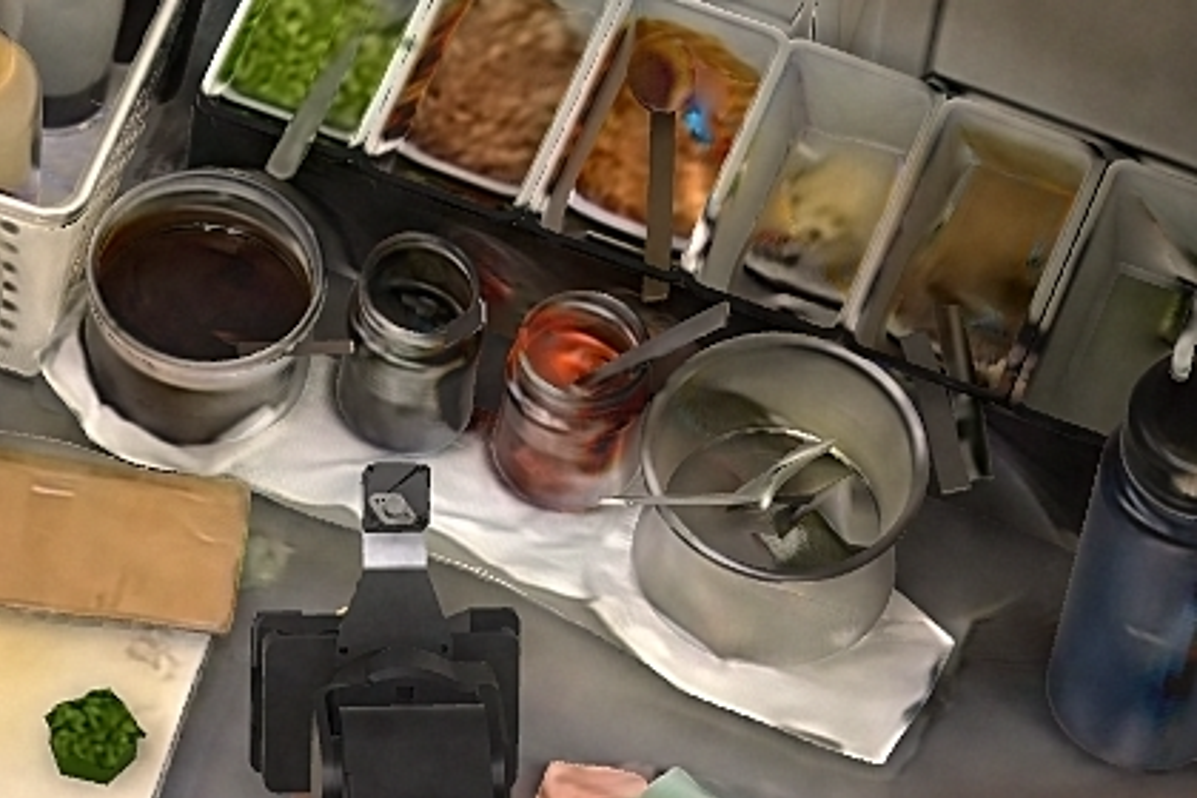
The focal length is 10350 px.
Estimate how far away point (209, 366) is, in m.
4.38
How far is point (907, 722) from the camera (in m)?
4.38
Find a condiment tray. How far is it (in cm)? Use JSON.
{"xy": [1061, 161], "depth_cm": 444.0}
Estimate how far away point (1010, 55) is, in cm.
441.7
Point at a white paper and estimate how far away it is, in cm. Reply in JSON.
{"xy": [810, 699], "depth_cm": 438.4}
